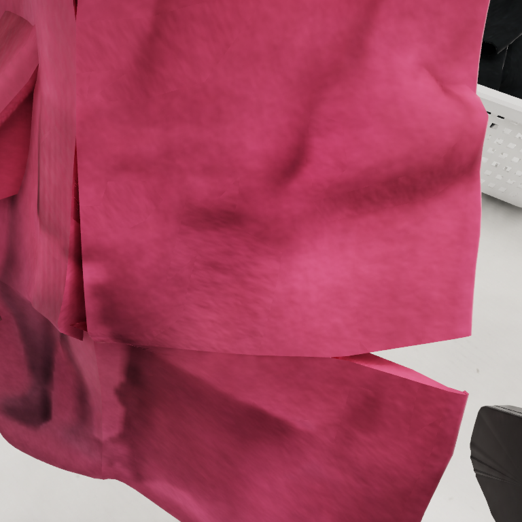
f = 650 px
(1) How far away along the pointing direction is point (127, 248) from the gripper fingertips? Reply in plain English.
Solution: The approach depth from the fingertips to point (127, 248) is about 0.016 meters.
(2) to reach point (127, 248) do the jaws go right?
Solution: No.
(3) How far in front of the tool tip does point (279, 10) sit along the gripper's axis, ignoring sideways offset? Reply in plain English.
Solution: The approach-axis offset between the TCP and point (279, 10) is 0.017 meters.
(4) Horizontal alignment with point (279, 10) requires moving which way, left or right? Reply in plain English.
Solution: To reach point (279, 10), the hand has to go right.
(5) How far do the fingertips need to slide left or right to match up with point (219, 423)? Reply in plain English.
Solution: Centering the tool tip on point (219, 423) calls for a sideways translation of 0.004 meters to the right.
